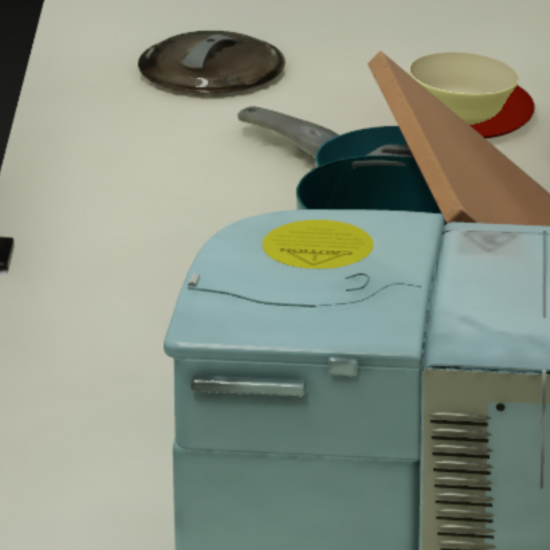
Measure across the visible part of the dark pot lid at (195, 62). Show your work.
Physical size ≈ 11.5 cm
Endpoints: (138, 62), (285, 62)
Apparent size = 285 - 138 = 147 px
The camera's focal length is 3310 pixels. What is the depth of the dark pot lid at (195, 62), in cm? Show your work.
Depth = focal length × physical size / apparent size = 3310 × 11.5 / 147 = 258.9 cm
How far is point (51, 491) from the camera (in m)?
2.025
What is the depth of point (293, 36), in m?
2.637
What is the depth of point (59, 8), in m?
2.700
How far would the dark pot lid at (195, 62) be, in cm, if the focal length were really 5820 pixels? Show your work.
Depth = focal length × physical size / apparent size = 5820 × 11.5 / 147 = 455.3 cm
